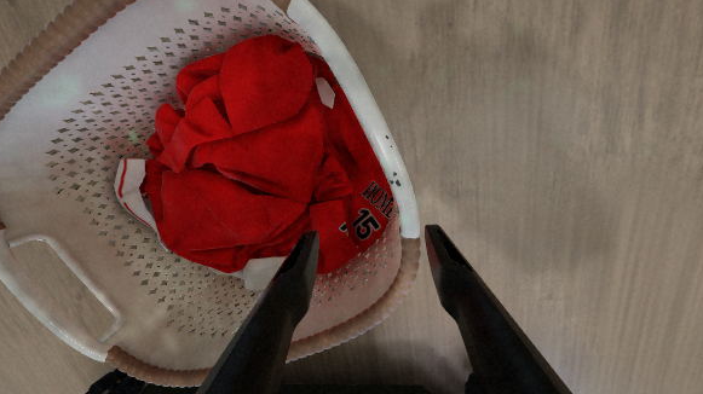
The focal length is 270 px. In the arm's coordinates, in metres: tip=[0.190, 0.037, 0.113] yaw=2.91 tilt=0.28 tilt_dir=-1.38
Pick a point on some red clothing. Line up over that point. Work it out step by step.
Red clothing: pixel (261, 116)
Where the gripper would land: (388, 163)
Error right in the picture ≈ -0.092 m
Error up in the picture ≈ 0.045 m
Picture right, in the arm's axes = (cos(yaw), sin(yaw)) = (cos(2.91), sin(2.91)) = (-0.973, 0.230)
Picture up, in the arm's axes = (-sin(yaw), cos(yaw)) = (-0.230, -0.973)
Move = error right · picture right + error up · picture up = -0.092 · (-0.973, 0.230) + 0.045 · (-0.230, -0.973) = (0.079, -0.065) m
New position = tip + move = (0.190, 0.037) + (0.079, -0.065) = (0.269, -0.028) m
Distance to move = √(0.079² + (-0.065)²) = 0.102 m
Lined up to begin with (within 0.02 m)? 0.102 ≥ 0.02, so no
